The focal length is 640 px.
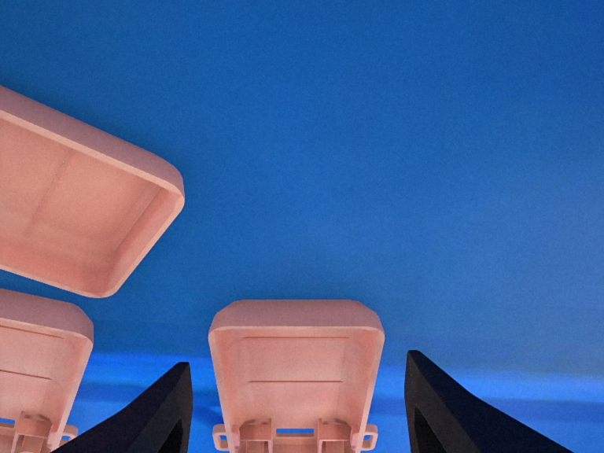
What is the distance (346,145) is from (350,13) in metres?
0.027

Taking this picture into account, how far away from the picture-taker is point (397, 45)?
10.3cm

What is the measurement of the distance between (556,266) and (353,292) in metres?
0.048

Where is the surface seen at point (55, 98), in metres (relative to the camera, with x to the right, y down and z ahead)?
(-0.043, -0.022, 0.111)

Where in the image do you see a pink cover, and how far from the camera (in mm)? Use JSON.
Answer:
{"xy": [301, 371], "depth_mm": 184}

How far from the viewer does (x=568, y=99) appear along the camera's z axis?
112mm

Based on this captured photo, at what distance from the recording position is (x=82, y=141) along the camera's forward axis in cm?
10.5

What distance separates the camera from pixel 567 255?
0.146 m

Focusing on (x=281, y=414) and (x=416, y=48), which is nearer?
(x=416, y=48)

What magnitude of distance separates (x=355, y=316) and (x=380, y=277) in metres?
0.011

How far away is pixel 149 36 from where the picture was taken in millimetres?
102

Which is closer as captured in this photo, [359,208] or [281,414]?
[359,208]

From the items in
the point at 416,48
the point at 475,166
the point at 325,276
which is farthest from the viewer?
the point at 325,276

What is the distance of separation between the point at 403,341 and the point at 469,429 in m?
0.063

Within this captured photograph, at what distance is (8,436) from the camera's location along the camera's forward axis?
21.3 centimetres

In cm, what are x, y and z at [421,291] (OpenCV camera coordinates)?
(2.9, 1.6, 15.6)

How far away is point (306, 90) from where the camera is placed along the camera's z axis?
110 millimetres

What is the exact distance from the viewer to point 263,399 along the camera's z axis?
7.77 inches
